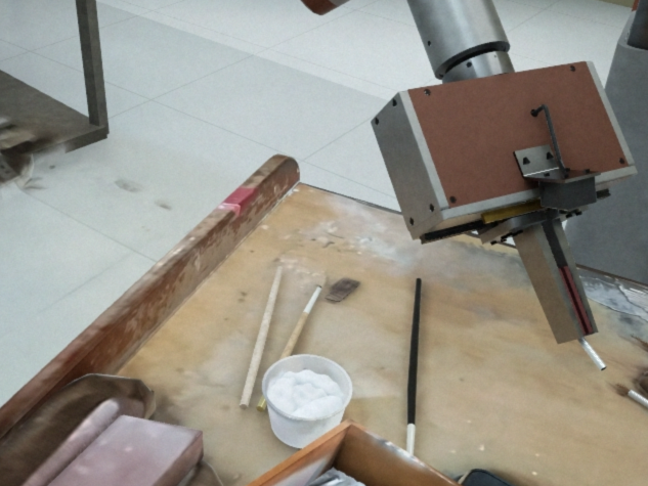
Q: Would you say point (639,37) or point (424,388) is farther from the camera?
A: Point (639,37).
Q: Which one is closer to the lens, point (133,231) or the brush at (305,313), in this image?
A: The brush at (305,313).
Q: What's the camera's distance to the thin black rod at (417,305)? Round it.
A: Approx. 54 centimetres.
Q: I want to know how far point (305,244) is from the camera. Round it.
A: Approx. 60 centimetres.
